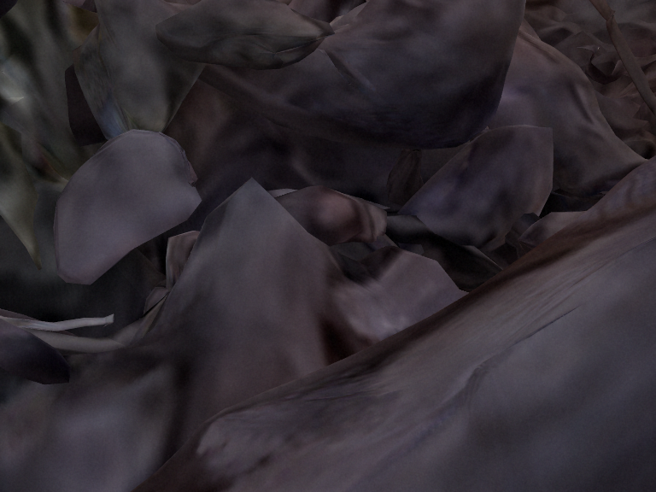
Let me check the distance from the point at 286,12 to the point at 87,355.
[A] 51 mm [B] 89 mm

B

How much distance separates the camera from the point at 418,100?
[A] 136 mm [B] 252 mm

B

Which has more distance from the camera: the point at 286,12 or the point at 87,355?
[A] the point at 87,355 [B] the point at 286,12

B

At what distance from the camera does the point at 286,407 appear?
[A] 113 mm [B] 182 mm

A

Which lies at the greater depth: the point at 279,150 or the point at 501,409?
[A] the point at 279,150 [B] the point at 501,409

A

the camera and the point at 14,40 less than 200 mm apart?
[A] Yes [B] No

B

